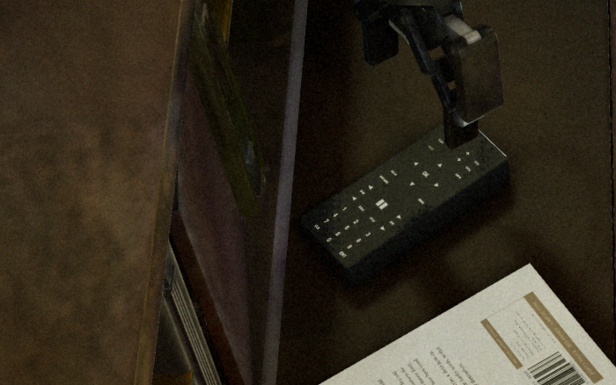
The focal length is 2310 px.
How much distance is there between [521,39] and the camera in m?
1.647

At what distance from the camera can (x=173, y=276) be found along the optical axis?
1.334 metres

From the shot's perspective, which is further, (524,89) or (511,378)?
(524,89)

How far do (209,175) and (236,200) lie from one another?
10.2 cm

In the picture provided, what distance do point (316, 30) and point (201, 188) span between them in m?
0.297

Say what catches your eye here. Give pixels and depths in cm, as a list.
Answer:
- remote control (354, 250): 153.2 cm

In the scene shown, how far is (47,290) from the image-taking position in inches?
50.01

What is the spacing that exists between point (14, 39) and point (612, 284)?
42.4 cm

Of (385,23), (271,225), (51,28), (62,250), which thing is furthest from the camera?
(271,225)

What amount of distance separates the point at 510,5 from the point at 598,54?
3.15 inches

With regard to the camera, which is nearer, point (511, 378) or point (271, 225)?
point (511, 378)

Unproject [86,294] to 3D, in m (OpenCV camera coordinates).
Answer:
(-0.121, 0.056, 1.264)

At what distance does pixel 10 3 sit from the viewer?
1.404 metres

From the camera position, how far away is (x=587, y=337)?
4.793 ft

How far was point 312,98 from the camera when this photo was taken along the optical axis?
1.649m

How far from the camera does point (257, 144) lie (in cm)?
159.1

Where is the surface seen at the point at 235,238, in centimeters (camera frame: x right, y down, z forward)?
(-4.8, 3.1, 153.5)

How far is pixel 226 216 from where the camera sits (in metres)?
1.510
